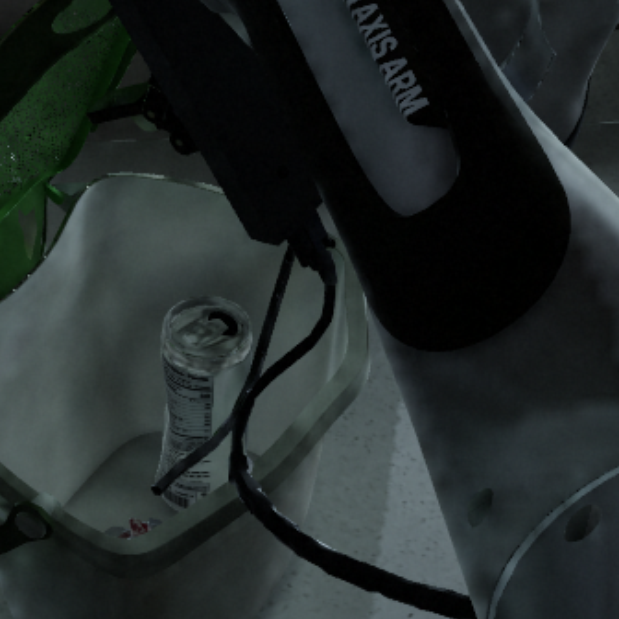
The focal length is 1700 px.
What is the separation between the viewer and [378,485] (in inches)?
46.90

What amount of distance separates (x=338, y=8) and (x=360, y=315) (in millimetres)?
539

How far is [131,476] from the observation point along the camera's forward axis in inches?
46.42

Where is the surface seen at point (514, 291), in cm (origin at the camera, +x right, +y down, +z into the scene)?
(5.2, -0.4, 43.2)

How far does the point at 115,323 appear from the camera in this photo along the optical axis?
1.129 metres

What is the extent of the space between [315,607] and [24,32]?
46.3 centimetres

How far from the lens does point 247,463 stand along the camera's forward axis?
71.3cm

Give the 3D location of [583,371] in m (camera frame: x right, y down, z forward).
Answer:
(0.069, 0.016, 0.425)

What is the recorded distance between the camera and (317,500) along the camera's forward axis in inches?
46.47

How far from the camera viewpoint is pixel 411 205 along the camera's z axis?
45.2 cm

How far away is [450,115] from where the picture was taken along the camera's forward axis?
455 millimetres

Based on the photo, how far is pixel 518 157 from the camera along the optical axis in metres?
0.443

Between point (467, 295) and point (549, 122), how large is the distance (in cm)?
19.6

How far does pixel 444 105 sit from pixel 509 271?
5.5 centimetres

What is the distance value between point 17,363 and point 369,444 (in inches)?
11.45

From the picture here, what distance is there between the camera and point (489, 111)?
0.453 m

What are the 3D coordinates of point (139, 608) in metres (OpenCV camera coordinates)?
(-0.092, 0.163, 0.957)
